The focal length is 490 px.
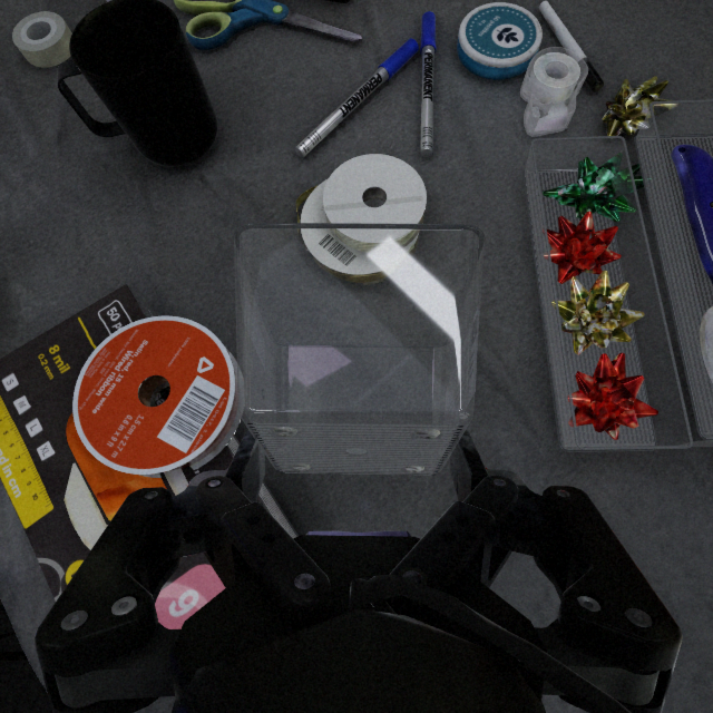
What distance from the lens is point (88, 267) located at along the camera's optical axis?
0.424m

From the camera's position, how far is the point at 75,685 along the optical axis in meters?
0.105

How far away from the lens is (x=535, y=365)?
380 mm

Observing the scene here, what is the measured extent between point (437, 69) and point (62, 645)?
526 mm

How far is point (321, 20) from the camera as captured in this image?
1.647 ft

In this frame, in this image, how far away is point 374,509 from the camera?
0.351m

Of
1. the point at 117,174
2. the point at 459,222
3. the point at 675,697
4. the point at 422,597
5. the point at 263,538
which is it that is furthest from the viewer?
the point at 117,174

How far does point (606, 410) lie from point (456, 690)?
31.2 cm

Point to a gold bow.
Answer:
[602,325]

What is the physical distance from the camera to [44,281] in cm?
42.4

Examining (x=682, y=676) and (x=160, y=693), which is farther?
(x=682, y=676)

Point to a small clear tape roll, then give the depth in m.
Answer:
(555,85), 0.438 m

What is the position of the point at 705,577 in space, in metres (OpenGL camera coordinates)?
(0.238, -0.150, -0.330)

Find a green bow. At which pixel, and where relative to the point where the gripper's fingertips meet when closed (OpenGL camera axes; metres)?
[593,188], offset (0.202, 0.181, -0.200)

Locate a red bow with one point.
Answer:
[613, 411]

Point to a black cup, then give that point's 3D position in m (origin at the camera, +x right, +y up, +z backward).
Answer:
(173, 90), at (-0.142, 0.205, -0.375)

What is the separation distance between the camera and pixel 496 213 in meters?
0.422

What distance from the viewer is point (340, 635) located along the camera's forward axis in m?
0.076

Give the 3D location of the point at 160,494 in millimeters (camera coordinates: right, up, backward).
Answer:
(-62, -43, -153)

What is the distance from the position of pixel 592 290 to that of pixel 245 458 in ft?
1.017

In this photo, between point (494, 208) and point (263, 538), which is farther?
point (494, 208)

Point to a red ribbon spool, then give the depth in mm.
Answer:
[114,422], 293 mm

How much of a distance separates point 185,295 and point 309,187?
0.146 metres
